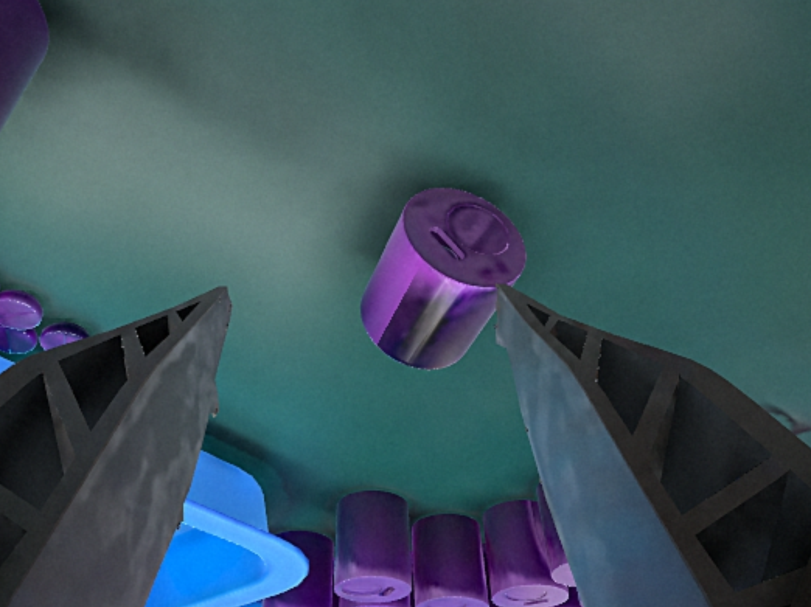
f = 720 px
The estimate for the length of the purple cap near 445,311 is 40 millimeters.
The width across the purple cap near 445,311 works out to 26 millimeters.
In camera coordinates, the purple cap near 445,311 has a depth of 144 millimeters.
